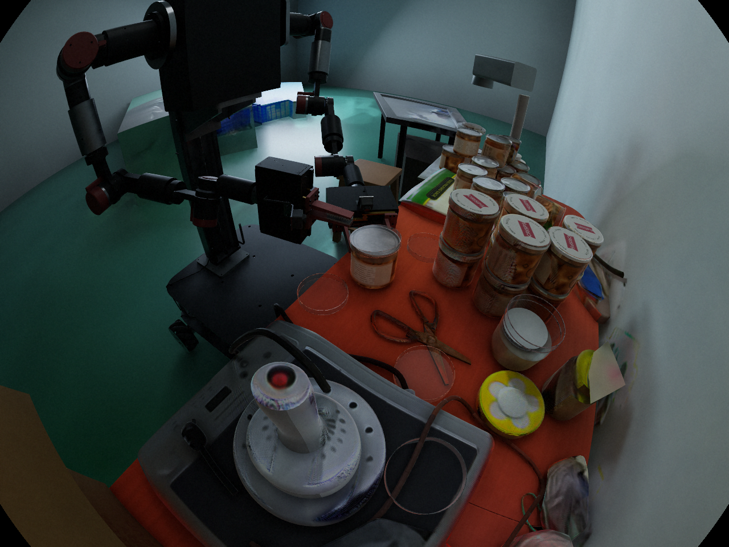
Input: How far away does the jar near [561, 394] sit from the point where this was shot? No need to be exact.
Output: 32 centimetres.
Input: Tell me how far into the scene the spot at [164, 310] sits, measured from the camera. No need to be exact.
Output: 132 centimetres.
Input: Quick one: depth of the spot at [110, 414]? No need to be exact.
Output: 86 centimetres.
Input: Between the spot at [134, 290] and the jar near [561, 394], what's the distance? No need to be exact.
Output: 196 centimetres.
